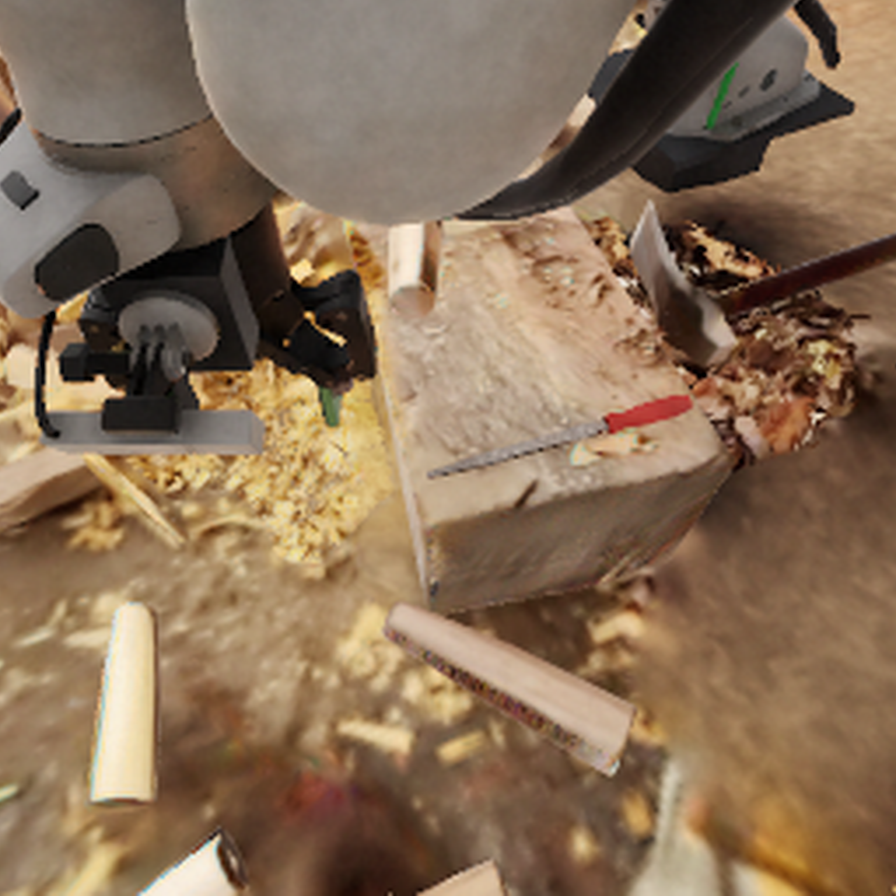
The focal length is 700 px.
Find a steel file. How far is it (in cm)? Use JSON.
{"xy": [652, 414], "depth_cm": 50.3}
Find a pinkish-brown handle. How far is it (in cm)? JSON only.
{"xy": [467, 663], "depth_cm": 54.5}
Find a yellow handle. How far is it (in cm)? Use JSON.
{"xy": [134, 764], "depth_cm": 52.0}
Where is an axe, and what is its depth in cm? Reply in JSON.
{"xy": [684, 323], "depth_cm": 66.9}
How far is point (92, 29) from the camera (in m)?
0.20
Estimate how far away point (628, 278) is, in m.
0.74
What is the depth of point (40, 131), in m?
0.24
